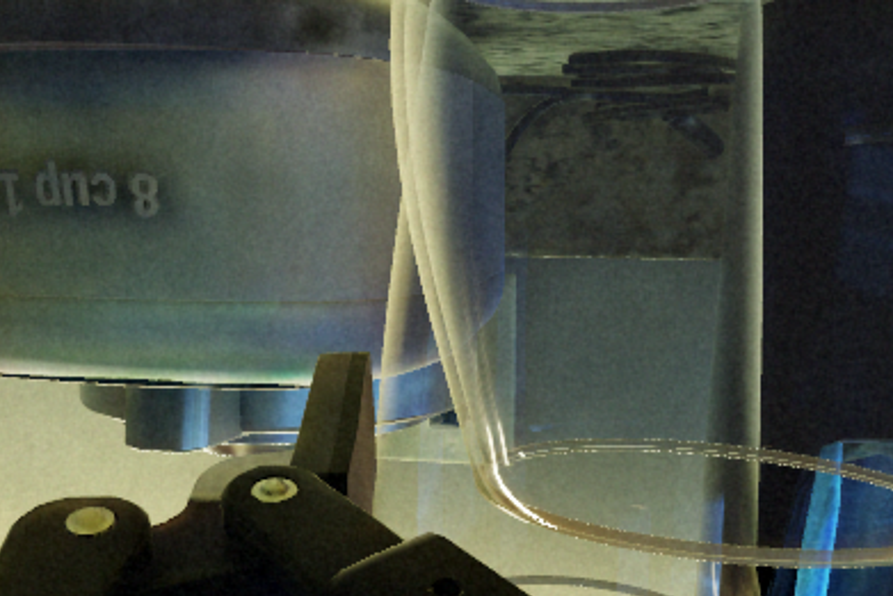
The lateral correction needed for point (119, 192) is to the left.
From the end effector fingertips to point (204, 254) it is 0.169 m.
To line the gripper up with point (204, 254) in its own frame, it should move 0.104 m to the left and 0.024 m down.
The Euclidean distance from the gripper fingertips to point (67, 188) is 0.192 m.
